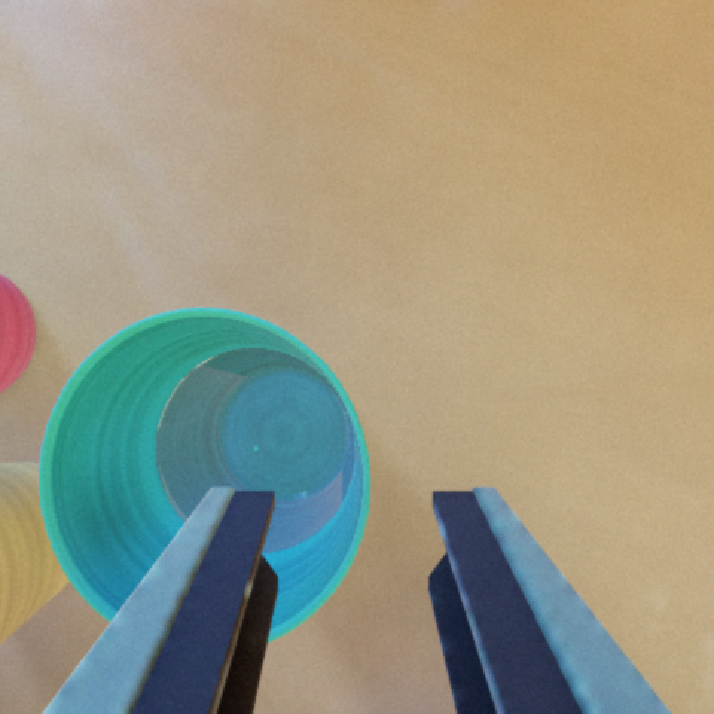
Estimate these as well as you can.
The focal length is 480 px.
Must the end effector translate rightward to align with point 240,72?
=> No
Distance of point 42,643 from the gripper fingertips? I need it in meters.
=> 0.184 meters
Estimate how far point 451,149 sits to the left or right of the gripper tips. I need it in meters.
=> 0.039 meters right
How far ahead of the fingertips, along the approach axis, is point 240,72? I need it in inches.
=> 5.4 inches
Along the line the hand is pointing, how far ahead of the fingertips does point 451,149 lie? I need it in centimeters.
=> 12.0 centimeters
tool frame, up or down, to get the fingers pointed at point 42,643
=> Down
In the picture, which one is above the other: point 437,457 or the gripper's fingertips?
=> Point 437,457
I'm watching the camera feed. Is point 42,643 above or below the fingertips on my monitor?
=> Below
